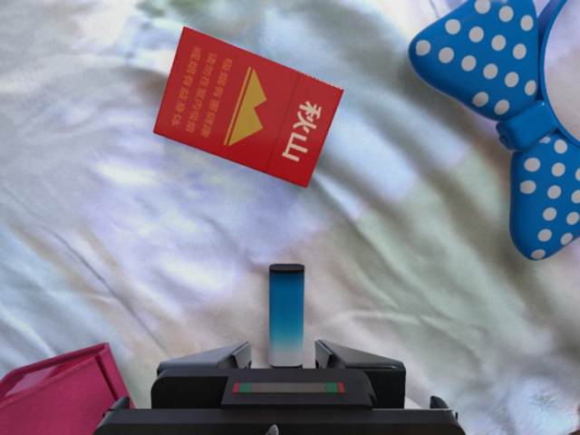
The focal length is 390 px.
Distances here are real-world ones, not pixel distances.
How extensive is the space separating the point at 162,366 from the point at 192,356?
16 millimetres

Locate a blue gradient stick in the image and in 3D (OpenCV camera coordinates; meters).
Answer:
[287, 329], at (-0.001, 0.069, 0.242)

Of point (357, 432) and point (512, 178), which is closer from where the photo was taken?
point (357, 432)

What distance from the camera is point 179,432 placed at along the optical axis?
10.5 cm

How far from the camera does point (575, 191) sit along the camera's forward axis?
22.4 cm

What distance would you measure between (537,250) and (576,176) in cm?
4.7

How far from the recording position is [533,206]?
0.226 meters

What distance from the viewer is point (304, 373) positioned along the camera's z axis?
0.127m

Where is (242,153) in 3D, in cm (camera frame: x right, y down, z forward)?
(-2.5, -3.4, 20.7)

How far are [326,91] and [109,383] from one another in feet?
0.725

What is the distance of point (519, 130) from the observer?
0.709ft

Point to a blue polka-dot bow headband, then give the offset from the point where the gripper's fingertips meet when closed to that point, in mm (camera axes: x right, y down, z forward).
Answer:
[544,214], offset (150, -75, 19)

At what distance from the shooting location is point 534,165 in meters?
0.222

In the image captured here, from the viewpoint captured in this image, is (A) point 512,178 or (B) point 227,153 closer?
(B) point 227,153

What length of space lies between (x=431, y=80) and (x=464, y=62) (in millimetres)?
18

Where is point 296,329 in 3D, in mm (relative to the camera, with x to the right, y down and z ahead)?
(4, 69, 242)

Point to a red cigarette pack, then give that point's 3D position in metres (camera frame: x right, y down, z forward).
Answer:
[209, 104], at (-0.041, -0.058, 0.201)

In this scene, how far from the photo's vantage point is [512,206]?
0.235m

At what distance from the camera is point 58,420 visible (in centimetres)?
22.5

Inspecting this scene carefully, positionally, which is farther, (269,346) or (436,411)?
(269,346)
